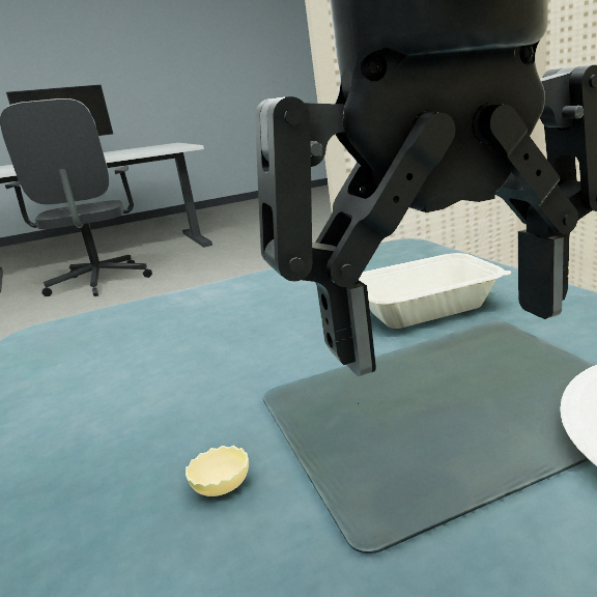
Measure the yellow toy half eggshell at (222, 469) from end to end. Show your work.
Actual size ≈ 4.7 cm
Edge pixels: (186, 477), (248, 465)
Size in the image = √((248 - 186)² + (477 - 465)²) = 63 px
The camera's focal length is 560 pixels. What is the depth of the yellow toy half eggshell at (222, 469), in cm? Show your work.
Distance from the camera = focal length × actual size / size in the image = 560 × 4.7 / 63 = 41.8 cm
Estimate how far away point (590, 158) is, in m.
0.23
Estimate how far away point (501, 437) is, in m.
0.45
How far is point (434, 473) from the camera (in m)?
0.42
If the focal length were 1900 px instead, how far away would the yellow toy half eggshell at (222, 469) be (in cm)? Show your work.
Distance from the camera = focal length × actual size / size in the image = 1900 × 4.7 / 63 = 141.7 cm
